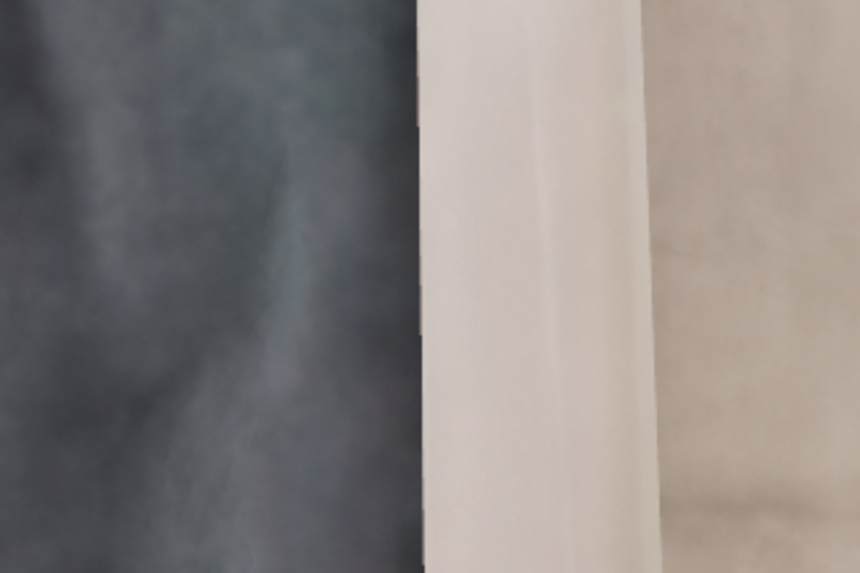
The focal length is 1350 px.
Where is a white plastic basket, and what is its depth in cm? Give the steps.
Position in the image: (539, 365)
Opposite edges: (425, 492), (659, 489)
Size in pixels = sqrt((659 - 425)**2 + (492 - 489)**2) = 234 px
Real size ~ 1.3 cm
Depth = focal length * real size / size in pixels = 1350 * 1.3 / 234 = 7.5 cm
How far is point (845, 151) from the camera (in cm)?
20.1
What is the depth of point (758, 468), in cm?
20.7
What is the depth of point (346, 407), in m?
0.099
